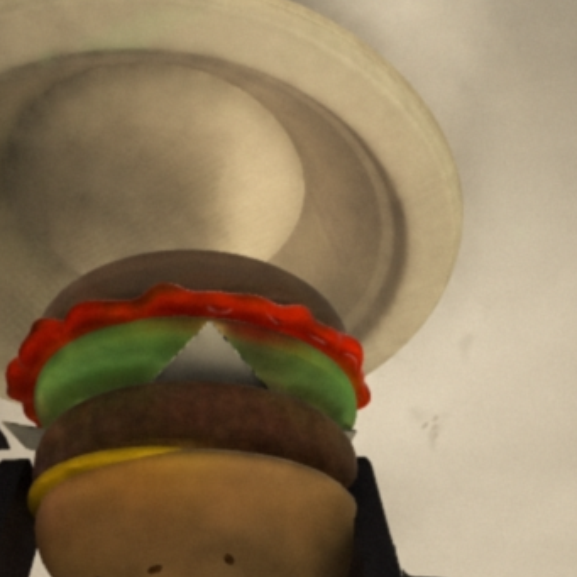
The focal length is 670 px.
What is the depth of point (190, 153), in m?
0.191
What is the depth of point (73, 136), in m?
0.187
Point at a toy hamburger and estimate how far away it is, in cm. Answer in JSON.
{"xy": [144, 386], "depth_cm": 12.1}
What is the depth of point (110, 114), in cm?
18.1
